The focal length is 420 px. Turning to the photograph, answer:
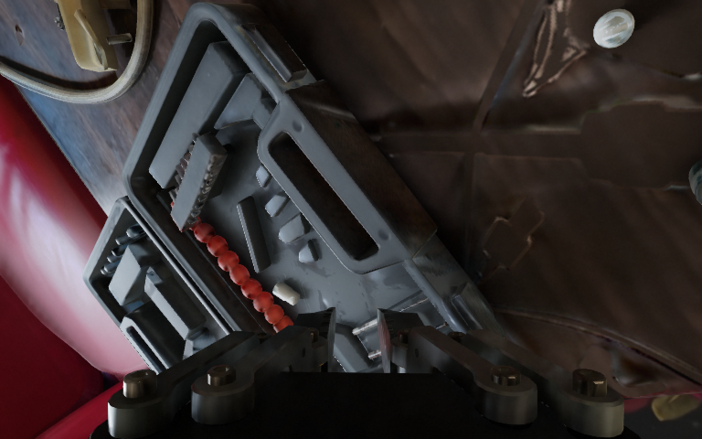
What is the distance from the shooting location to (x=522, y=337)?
0.21 metres

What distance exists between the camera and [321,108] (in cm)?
19.2

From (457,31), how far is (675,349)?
6.14 inches

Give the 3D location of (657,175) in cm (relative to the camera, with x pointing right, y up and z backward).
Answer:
(10.9, 1.6, -15.0)

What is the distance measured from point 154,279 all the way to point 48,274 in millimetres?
454

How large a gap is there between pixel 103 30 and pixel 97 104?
0.08 meters

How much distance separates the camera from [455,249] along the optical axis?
0.21 m

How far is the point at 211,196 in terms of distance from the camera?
0.899ft

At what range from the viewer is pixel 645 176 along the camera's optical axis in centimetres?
15.2

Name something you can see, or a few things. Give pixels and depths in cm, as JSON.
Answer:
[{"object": "small off-white cylinder", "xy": [277, 291], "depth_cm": 27.9}, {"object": "cream power cable", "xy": [83, 99], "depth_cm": 31.4}, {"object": "red flexible shaft", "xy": [200, 233], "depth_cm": 29.0}, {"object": "bit holder", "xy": [186, 198], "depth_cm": 26.0}]

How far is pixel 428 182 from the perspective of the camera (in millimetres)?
200

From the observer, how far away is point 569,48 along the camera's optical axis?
14.8 centimetres

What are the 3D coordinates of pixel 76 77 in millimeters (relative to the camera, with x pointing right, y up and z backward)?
(-211, 109, -323)

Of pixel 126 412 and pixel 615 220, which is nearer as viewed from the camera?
pixel 126 412

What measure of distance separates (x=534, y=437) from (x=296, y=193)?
0.511 ft

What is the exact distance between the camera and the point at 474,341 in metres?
0.10

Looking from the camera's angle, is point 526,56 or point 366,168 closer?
point 526,56

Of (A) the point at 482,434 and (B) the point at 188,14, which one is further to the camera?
(B) the point at 188,14
